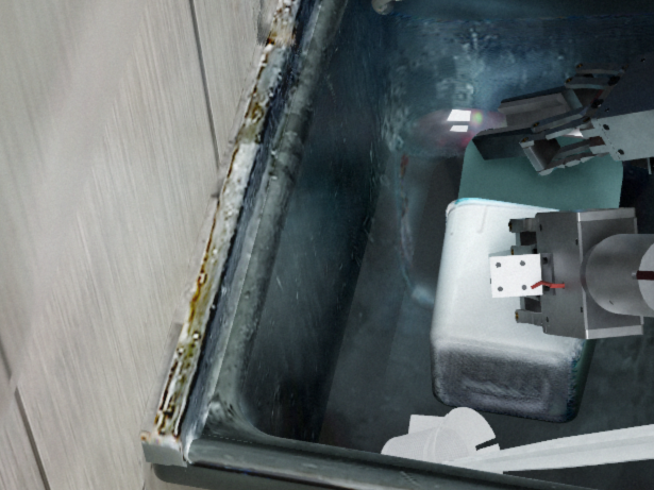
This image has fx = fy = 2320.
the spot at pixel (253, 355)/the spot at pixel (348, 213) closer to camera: the spot at pixel (253, 355)
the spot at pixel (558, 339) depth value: 166 centimeters
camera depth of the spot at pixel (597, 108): 171 centimeters
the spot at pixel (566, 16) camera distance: 182 centimeters
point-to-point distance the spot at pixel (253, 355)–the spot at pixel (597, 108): 36 centimeters
